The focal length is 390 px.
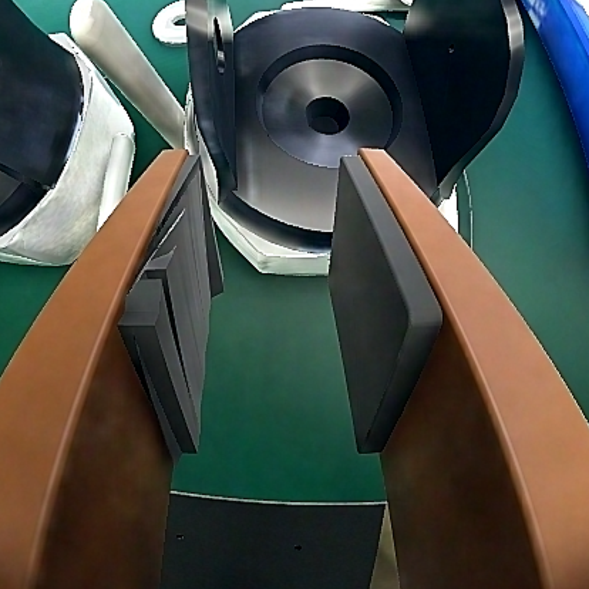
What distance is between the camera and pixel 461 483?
0.025 metres

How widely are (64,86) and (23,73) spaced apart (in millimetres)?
24

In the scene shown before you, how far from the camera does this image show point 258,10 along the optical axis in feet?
0.681

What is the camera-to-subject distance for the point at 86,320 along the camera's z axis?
0.027 meters

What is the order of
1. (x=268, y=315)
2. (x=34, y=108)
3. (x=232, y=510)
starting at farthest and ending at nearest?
1. (x=232, y=510)
2. (x=268, y=315)
3. (x=34, y=108)

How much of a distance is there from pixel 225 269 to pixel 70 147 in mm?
98

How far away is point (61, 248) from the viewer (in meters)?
0.169

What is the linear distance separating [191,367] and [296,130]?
0.120 metres

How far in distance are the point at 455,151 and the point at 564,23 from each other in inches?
8.46

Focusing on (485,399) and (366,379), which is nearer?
(485,399)

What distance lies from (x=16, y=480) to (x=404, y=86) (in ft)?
0.522

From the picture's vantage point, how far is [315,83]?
141 mm

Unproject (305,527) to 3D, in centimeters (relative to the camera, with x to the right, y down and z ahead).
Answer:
(2.3, 37.7, 55.1)

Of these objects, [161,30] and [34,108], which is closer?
[34,108]

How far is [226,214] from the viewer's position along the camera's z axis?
140 millimetres

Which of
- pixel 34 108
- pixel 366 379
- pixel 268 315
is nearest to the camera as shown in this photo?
pixel 366 379

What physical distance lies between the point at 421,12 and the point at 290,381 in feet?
0.577

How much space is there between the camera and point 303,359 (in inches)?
7.70

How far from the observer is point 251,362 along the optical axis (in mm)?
194

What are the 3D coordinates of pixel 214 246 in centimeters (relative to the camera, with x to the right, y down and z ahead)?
(-1.3, -0.8, 6.3)

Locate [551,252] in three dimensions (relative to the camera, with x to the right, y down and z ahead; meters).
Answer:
(0.161, -0.024, 0.205)

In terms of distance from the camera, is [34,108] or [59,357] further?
[34,108]

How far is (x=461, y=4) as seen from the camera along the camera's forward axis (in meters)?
0.084
